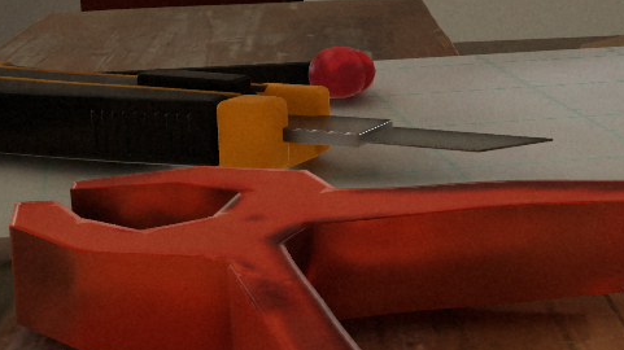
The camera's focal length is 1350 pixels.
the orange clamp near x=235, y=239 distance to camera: 0.231 meters
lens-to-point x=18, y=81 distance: 0.363 meters
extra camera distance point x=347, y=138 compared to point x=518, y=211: 0.078 meters
